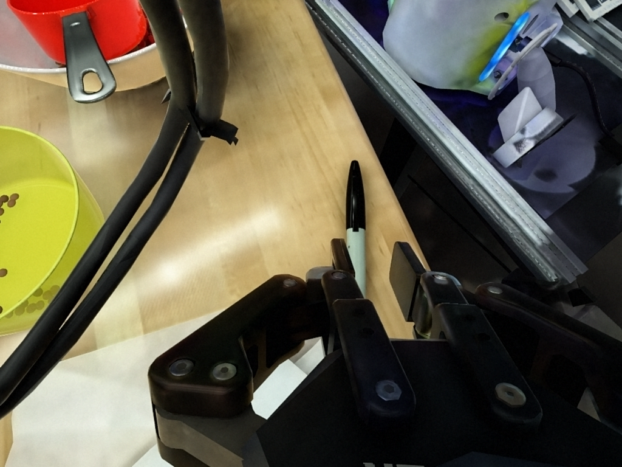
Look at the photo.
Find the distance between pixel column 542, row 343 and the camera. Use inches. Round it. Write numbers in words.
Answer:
four inches
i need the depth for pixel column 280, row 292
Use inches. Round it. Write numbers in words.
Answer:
four inches
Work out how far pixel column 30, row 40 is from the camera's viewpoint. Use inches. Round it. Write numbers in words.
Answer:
nine inches
